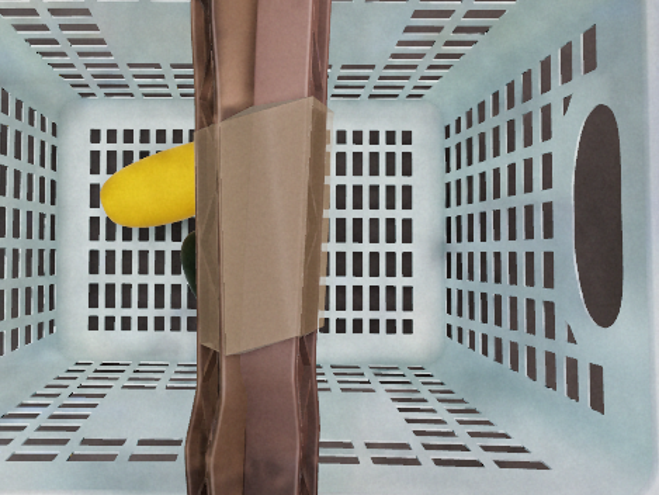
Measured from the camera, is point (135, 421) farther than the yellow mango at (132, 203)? Nope.
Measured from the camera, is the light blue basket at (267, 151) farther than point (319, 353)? Nope.
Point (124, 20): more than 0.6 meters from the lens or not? Nope.
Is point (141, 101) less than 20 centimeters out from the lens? Nope.
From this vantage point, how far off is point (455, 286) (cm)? Point (455, 286) sits about 39.6 centimeters away.
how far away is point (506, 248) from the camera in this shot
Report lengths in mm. 337 millimeters or so.
